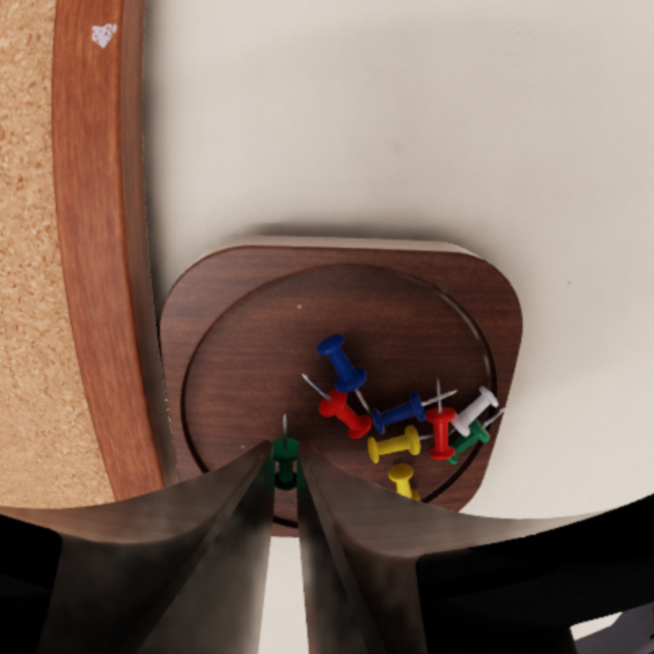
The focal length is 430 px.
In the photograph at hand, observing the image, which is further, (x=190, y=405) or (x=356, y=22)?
(x=190, y=405)

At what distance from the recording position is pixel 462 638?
0.059ft

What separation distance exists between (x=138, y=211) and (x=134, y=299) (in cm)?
2.1

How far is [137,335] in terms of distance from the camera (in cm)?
9.4

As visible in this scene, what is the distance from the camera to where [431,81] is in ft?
0.295

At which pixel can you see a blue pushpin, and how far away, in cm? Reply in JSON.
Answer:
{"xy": [333, 345], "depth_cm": 9.4}

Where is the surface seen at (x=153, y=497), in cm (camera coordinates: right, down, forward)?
(-2.0, 2.0, 4.4)

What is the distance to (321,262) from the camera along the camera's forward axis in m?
0.091

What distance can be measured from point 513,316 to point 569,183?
4.3 centimetres

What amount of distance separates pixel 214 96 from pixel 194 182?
0.022 metres

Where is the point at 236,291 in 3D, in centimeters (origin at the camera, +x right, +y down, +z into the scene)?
(-2.0, -0.8, 9.2)

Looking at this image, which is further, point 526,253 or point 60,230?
point 526,253

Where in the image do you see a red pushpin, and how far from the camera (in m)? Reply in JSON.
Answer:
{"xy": [436, 416], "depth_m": 0.103}

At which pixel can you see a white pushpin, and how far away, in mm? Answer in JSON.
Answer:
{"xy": [471, 410], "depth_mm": 106}

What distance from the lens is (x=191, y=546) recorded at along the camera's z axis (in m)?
0.030

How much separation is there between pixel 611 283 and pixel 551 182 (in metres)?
0.040

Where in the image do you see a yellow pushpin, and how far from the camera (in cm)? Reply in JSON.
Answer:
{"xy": [410, 444], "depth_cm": 10.6}

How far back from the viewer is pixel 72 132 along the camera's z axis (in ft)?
0.241

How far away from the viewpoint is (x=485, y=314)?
0.322 feet

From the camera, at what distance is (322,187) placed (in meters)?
0.098

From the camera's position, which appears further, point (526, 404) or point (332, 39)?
point (526, 404)
